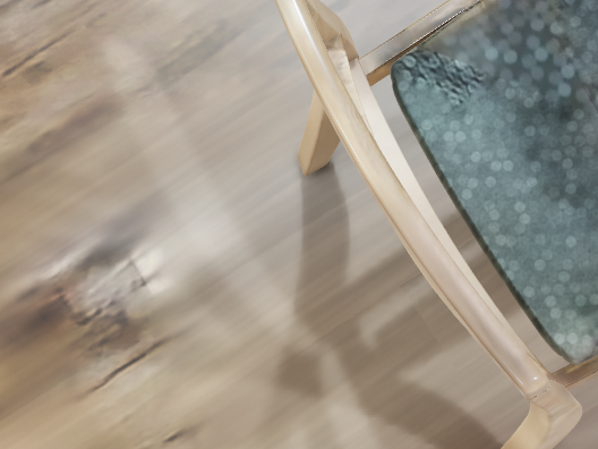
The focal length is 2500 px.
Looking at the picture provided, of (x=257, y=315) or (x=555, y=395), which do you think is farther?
(x=257, y=315)

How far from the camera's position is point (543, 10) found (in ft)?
8.711

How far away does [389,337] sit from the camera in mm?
3053

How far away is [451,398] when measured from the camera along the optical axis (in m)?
3.036

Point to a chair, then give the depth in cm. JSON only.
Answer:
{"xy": [566, 219], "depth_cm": 260.9}

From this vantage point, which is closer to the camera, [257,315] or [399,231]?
[399,231]

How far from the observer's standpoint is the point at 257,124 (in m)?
3.110

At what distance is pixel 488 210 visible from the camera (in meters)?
2.614

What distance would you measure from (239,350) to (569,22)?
65.3 cm

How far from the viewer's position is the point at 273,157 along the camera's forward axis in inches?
122.10

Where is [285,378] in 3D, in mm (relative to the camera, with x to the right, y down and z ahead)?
(-16, 187, 3046)

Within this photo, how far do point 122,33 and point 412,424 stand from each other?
23.99 inches

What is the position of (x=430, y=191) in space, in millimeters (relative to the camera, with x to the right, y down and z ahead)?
(163, -41, 3088)

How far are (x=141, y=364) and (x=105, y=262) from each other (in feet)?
0.441

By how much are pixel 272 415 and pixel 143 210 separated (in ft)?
0.988

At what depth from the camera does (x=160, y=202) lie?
3093 millimetres

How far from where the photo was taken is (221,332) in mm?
3059
